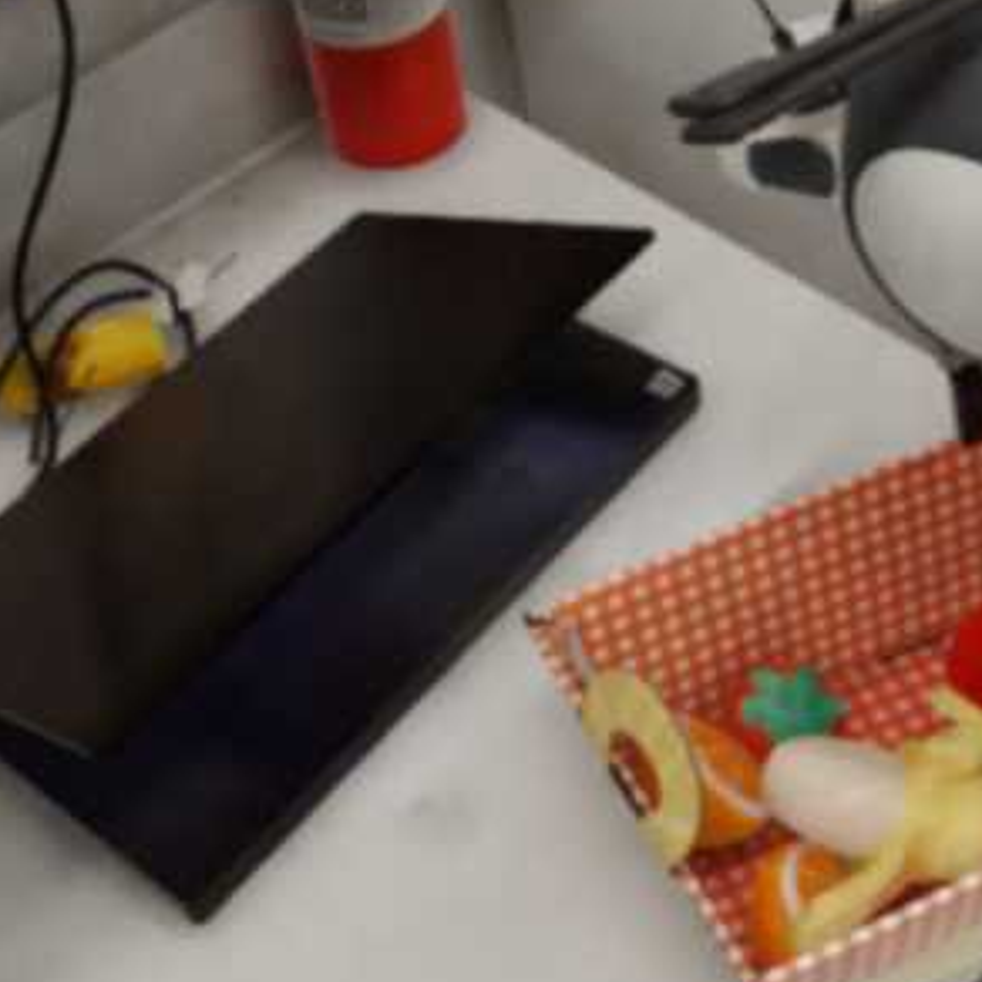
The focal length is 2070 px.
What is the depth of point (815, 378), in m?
1.025
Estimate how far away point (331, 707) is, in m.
0.895
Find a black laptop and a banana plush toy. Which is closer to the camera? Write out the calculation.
Black laptop: pixel (391, 378), depth ≈ 94.7 cm
Banana plush toy: pixel (876, 822), depth ≈ 76.9 cm
Comparison: 76.9 < 94.7
Closer: banana plush toy
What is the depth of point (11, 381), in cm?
106.4
